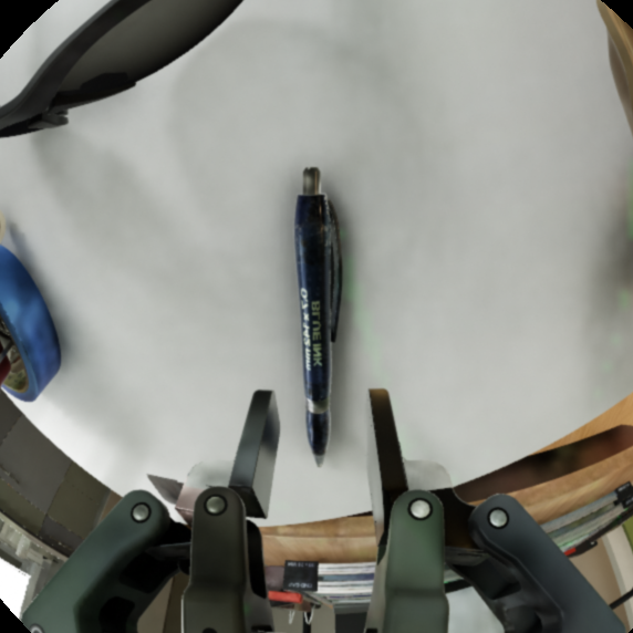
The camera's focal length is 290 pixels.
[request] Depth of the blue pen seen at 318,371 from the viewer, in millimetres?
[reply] I'd estimate 105 mm.
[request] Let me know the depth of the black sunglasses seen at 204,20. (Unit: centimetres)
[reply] Estimated at 4.5 cm.
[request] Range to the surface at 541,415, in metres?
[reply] Around 0.136 m.
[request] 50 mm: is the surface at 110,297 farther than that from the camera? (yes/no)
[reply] yes
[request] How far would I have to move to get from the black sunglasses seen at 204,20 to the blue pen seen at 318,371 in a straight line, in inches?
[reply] Roughly 4.7 in.
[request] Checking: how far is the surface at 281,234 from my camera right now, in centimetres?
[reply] About 9.2 cm from the camera.
